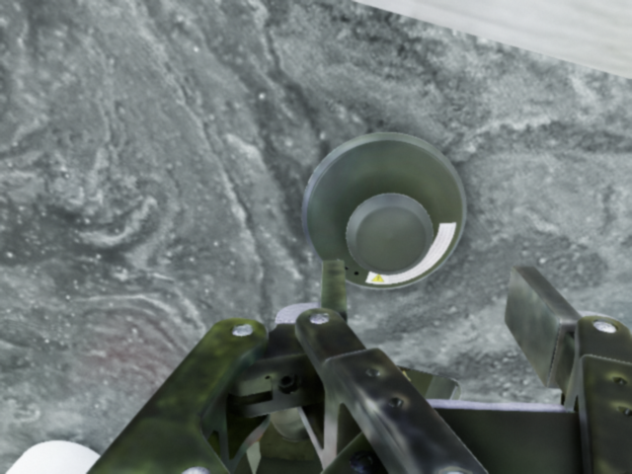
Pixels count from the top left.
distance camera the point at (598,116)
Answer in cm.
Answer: about 23.8 centimeters
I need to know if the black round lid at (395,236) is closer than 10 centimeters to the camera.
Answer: nope
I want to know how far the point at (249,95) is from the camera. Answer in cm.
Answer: about 24.1 centimeters
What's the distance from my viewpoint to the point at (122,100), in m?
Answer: about 0.244 meters
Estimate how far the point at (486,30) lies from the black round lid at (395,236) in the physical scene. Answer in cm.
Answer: about 95.5 centimeters
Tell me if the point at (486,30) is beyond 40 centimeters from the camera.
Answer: yep
